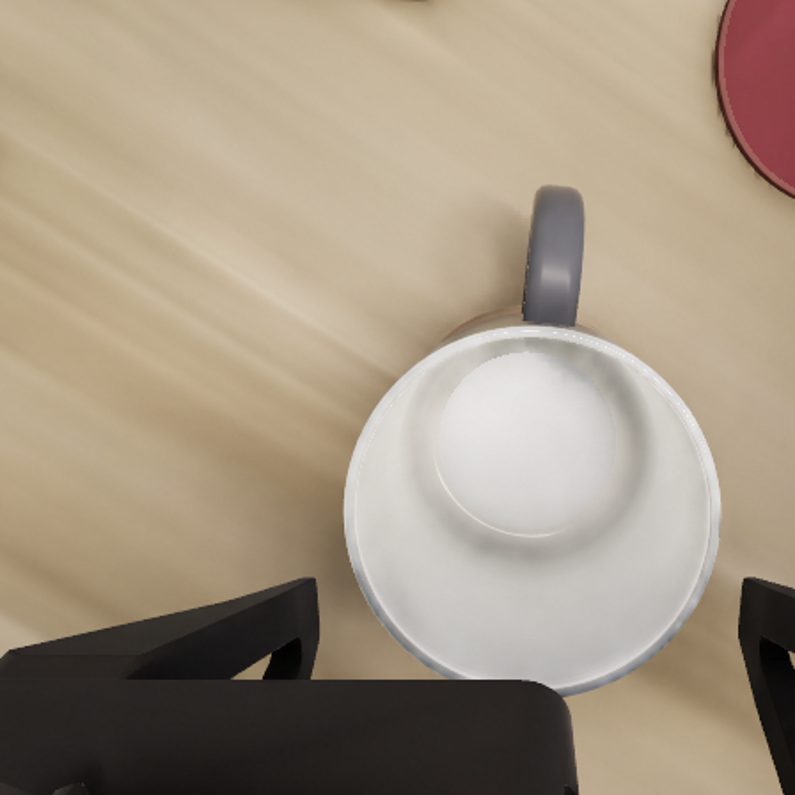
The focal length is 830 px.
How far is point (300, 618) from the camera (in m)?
0.162
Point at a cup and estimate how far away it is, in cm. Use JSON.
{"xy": [550, 542], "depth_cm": 26.1}
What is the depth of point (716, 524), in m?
0.174
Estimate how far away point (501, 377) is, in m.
0.254
